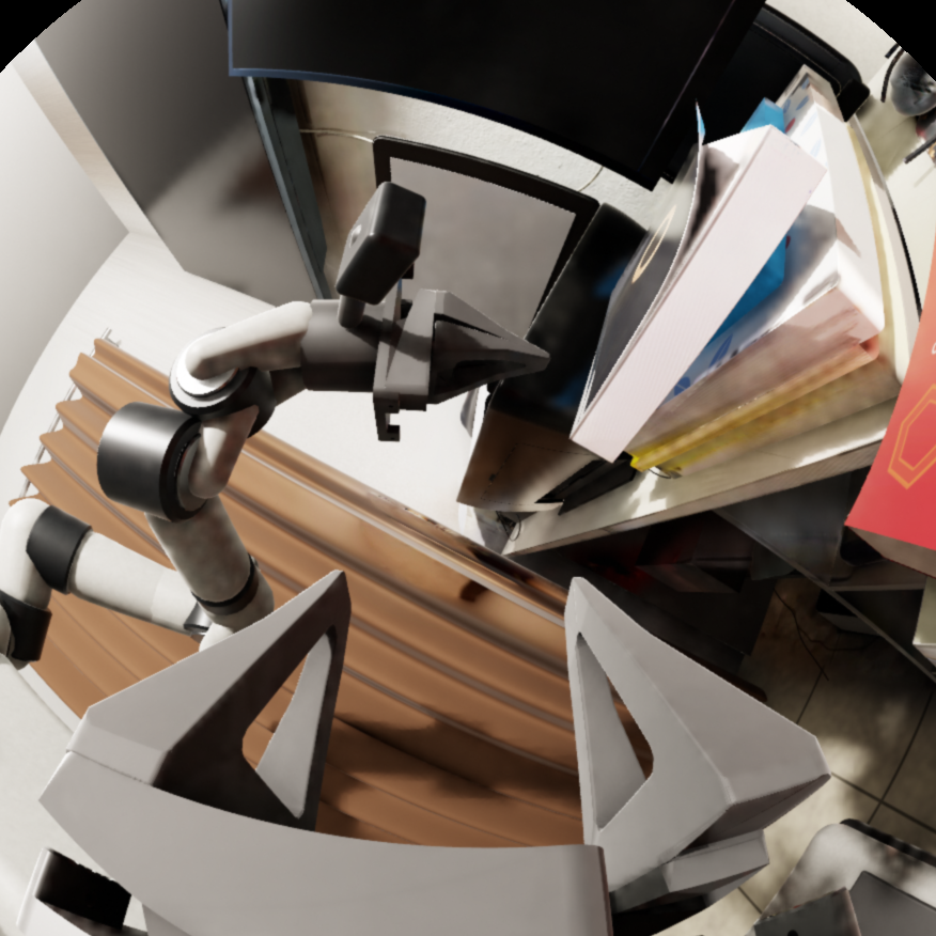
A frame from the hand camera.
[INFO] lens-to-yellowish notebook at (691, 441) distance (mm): 221
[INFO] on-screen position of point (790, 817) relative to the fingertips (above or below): below
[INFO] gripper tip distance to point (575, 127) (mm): 282
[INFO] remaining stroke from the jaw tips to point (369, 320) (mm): 156
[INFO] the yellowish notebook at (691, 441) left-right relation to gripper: right
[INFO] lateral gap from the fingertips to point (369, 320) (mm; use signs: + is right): -54
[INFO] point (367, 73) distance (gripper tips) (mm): 350
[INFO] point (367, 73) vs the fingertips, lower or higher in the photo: higher
